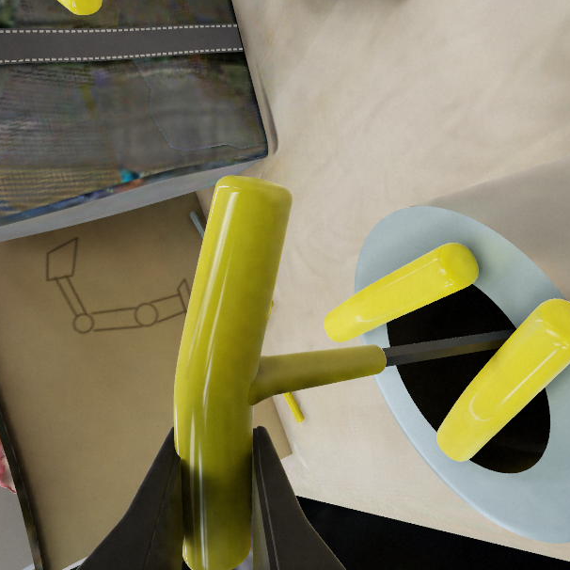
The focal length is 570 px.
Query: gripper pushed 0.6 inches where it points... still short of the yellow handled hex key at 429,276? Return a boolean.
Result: true
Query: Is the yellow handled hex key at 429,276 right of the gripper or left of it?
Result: right
